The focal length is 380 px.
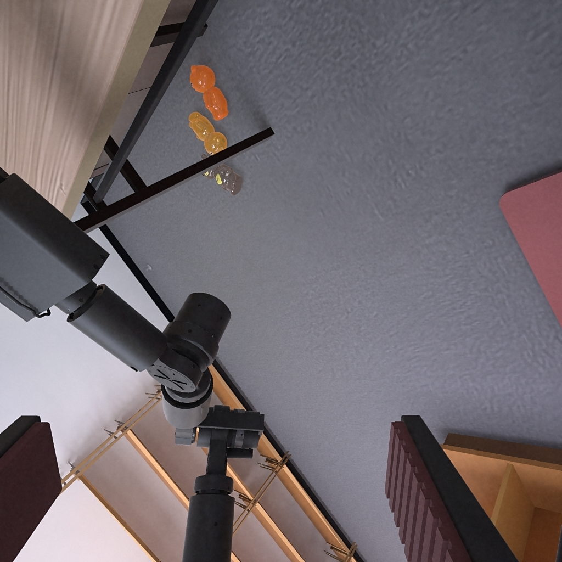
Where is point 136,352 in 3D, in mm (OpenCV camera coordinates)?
(-139, 69, 368)

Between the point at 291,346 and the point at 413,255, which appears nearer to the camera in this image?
the point at 413,255

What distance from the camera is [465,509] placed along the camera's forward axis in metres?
0.07

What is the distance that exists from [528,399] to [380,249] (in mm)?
637

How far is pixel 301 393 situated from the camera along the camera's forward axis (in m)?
2.01

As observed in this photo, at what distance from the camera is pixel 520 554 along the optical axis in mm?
1130

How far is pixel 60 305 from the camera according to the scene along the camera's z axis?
1.100 feet

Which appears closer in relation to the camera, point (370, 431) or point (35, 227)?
point (35, 227)

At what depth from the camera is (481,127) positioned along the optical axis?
32.94 inches

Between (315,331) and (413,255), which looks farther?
(315,331)

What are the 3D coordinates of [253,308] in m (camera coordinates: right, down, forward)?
(-0.133, 0.131, 1.832)

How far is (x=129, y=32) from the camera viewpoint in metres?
0.28

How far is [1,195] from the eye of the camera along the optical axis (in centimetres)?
27.6

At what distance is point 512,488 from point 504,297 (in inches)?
24.46

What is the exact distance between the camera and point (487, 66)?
2.527 feet

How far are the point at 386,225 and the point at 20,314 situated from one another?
3.192 ft

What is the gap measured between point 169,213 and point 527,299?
1486 millimetres
